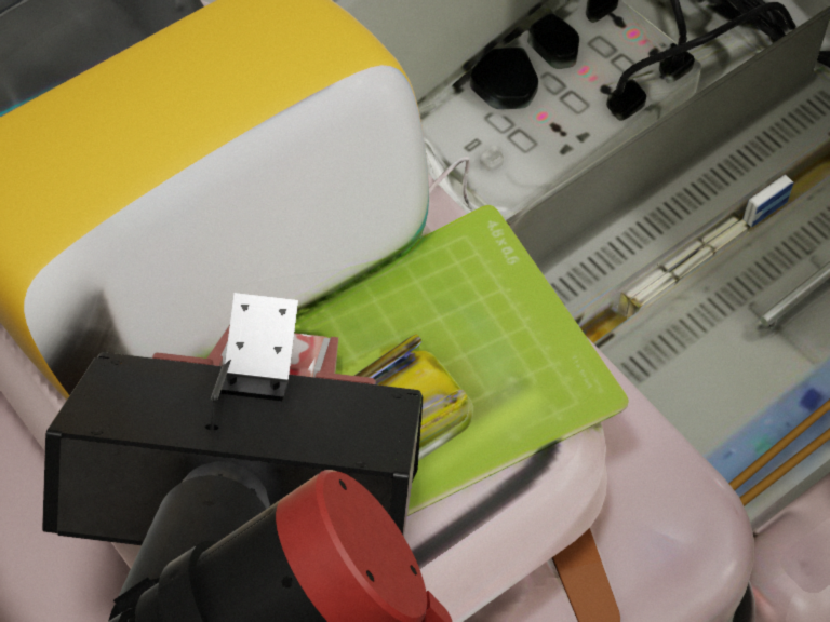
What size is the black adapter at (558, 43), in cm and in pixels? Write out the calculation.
Real size ≈ 4.6 cm
Edge pixels: (536, 21), (576, 61)
Size in the image = sqrt((576 - 536)^2 + (61 - 21)^2) = 57 px
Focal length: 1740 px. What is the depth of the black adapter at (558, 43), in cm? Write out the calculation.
Depth = focal length * real size / size in the image = 1740 * 4.6 / 57 = 140.4 cm
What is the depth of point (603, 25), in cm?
139.0
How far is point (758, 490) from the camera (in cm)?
114.1
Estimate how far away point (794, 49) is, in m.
1.278
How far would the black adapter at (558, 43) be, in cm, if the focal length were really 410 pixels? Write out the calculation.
Depth = focal length * real size / size in the image = 410 * 4.6 / 57 = 33.1 cm
